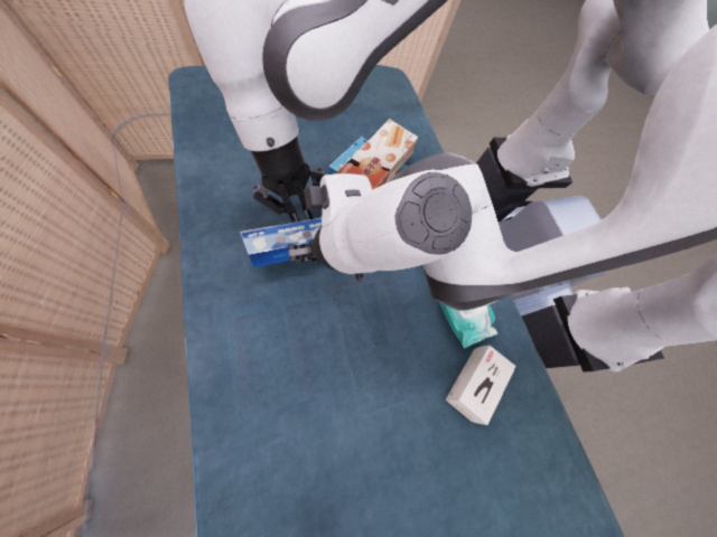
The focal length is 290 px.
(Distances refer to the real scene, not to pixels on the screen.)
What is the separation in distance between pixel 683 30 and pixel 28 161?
4.429 ft

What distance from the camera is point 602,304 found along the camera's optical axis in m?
0.606

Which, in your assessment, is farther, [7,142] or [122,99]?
[122,99]

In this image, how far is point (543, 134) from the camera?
71.1cm

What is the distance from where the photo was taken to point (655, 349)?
0.554m

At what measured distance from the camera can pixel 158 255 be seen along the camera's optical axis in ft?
4.181

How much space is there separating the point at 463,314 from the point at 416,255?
39.9 cm

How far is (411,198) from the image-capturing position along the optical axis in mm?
229

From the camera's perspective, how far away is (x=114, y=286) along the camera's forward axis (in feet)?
3.410

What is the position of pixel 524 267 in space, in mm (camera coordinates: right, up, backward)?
(164, 1, -282)

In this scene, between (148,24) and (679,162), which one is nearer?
(679,162)

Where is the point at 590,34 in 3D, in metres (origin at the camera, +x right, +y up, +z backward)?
(0.461, 0.465, -0.567)

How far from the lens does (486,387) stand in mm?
530

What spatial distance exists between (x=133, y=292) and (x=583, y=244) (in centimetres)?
142.3

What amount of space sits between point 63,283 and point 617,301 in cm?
140.9

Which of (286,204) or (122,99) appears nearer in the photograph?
(286,204)

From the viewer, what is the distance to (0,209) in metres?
0.652
